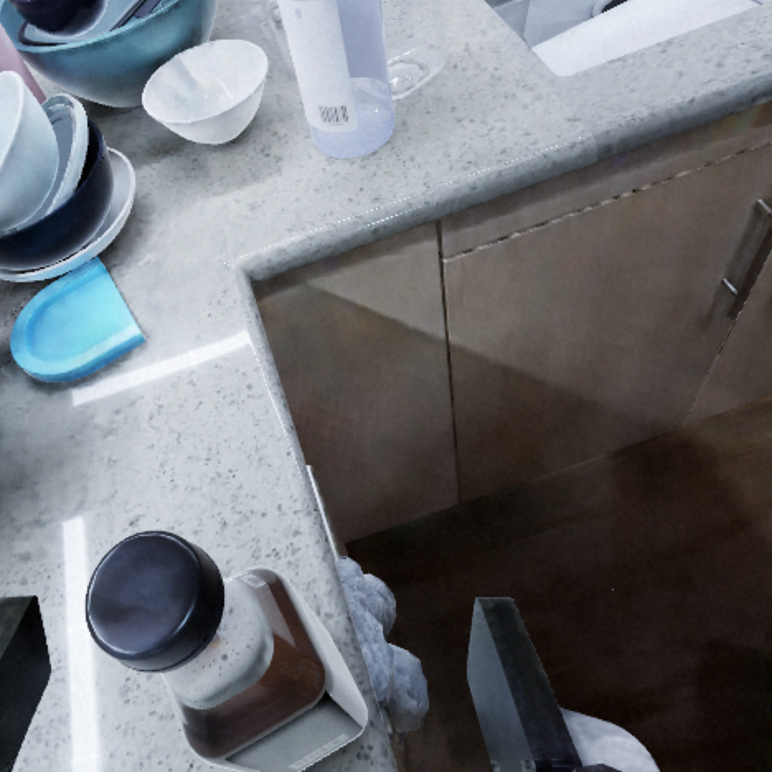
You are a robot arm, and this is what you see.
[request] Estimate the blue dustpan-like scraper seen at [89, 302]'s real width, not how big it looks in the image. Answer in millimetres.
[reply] 103
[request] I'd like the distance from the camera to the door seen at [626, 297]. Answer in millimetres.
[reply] 812
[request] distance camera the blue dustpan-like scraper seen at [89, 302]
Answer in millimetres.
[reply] 592
